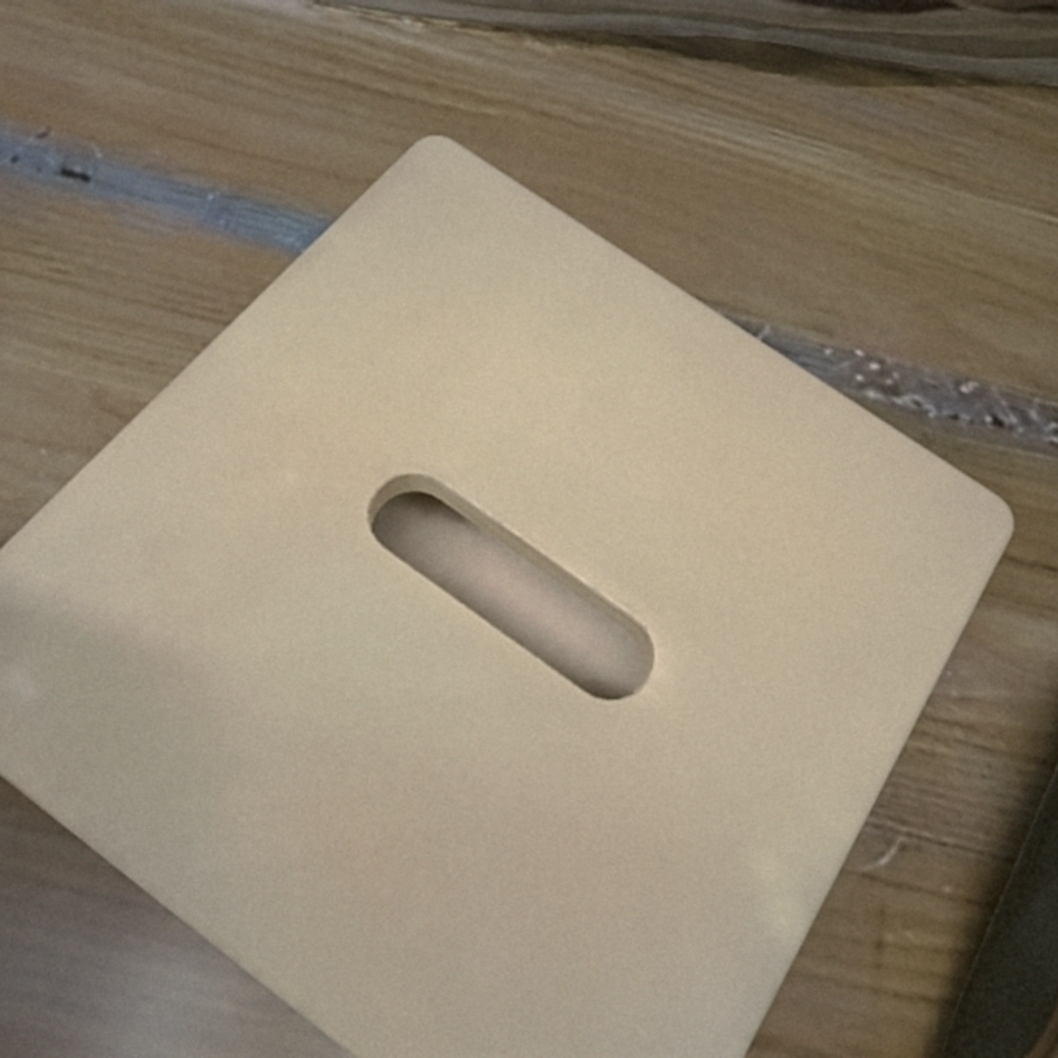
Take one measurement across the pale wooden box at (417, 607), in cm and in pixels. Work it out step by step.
True size ≈ 14.8 cm
Opposite edges: (132, 421), (834, 879)
Size in pixels = √((834 − 132)² + (879 − 421)²) = 838 px
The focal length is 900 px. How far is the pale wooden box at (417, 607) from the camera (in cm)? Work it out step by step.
Depth = focal length × true size / size in pixels = 900 × 14.8 / 838 = 15.9 cm
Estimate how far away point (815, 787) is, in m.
0.157
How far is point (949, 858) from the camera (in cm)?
26.7
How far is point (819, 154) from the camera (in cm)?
35.6
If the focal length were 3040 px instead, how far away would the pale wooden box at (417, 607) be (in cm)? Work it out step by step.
Depth = focal length × true size / size in pixels = 3040 × 14.8 / 838 = 53.7 cm
